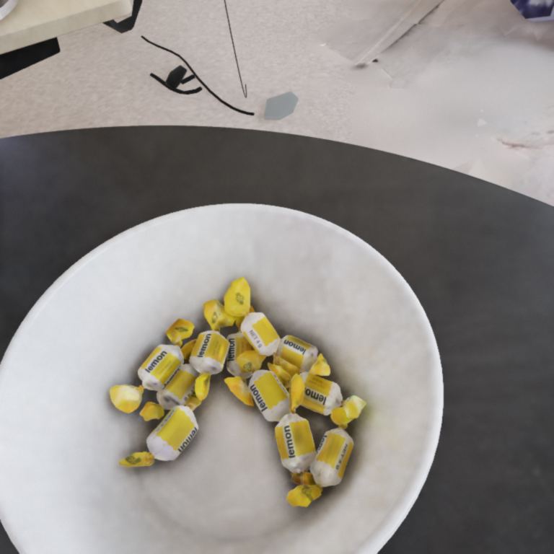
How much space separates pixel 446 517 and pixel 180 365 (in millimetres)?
142

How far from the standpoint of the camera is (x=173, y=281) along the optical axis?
0.723 feet

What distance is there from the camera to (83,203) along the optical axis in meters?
0.330

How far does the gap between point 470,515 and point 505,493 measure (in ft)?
0.064

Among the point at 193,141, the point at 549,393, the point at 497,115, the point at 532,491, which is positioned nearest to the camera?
the point at 532,491

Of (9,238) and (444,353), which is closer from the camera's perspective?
(444,353)

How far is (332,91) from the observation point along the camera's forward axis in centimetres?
179.3

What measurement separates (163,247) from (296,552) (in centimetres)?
14.0

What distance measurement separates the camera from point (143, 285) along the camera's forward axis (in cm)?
21.2

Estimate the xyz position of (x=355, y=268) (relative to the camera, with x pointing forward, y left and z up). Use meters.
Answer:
(0.192, -0.035, 0.004)

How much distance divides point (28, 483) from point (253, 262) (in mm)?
131

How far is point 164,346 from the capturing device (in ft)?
0.711

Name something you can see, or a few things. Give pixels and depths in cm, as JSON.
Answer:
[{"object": "sweet", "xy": [290, 431], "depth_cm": 19.0}]

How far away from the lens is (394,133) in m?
1.594

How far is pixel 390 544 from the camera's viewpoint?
0.184 metres

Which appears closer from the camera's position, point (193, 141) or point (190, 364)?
point (190, 364)

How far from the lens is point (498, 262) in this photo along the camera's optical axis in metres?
0.273

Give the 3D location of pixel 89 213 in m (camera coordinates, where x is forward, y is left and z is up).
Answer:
(0.322, 0.142, 0.048)
